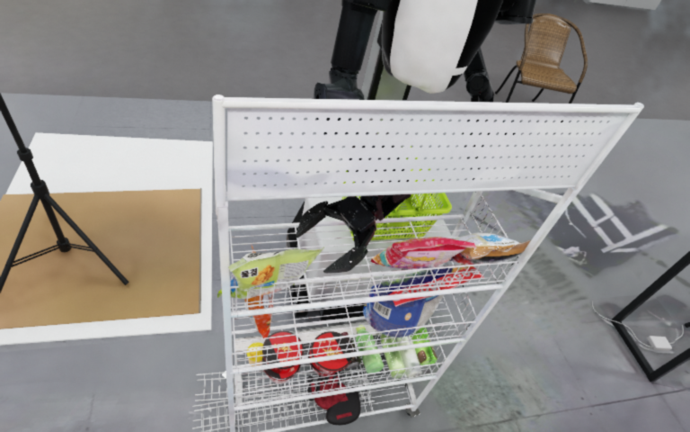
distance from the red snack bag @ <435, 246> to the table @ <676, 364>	1.7 metres.
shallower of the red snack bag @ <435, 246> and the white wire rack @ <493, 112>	The white wire rack.
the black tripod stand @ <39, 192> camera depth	1.7 metres.
